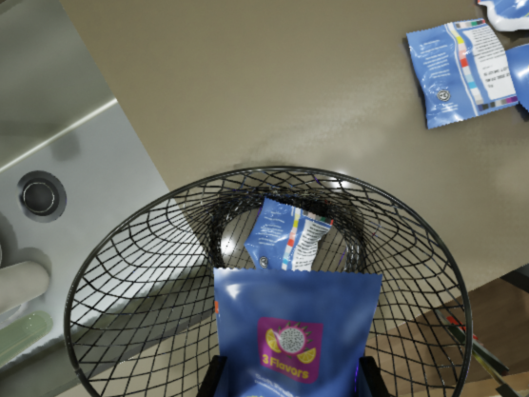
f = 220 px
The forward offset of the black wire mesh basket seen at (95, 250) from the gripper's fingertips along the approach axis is 6 millimeters.
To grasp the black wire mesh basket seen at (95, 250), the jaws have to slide left.
